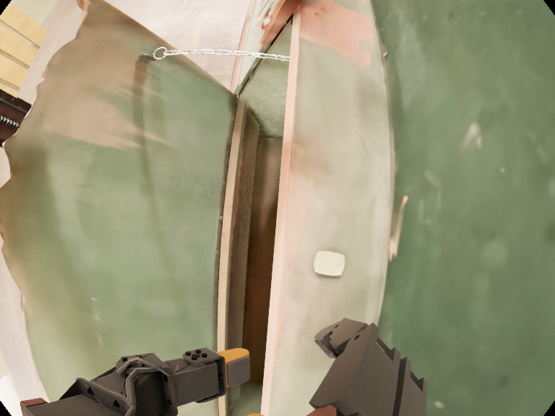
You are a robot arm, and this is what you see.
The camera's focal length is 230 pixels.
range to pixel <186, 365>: 121 mm.
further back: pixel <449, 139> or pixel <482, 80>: Pixel <449, 139>.
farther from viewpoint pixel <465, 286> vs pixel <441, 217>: Pixel <441, 217>.
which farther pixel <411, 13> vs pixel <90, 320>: Pixel <90, 320>.
